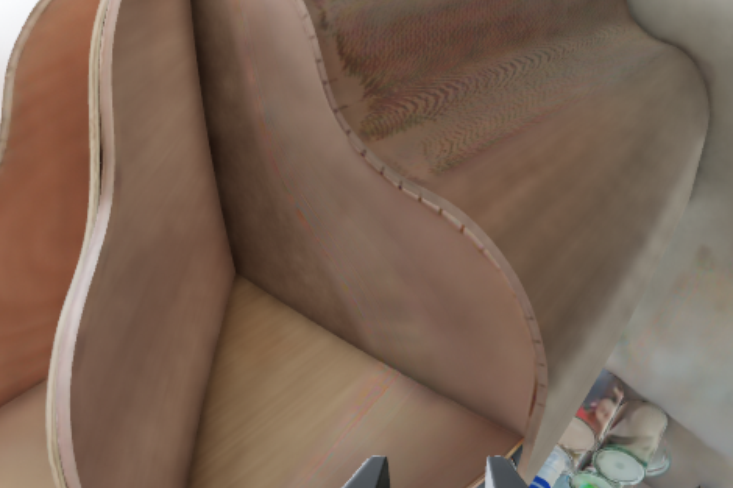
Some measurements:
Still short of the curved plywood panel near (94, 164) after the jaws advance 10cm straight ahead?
yes

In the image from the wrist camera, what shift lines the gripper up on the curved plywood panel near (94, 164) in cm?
left by 23.5cm; up by 1.8cm

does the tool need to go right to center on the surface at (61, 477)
no

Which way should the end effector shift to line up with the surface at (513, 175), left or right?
right

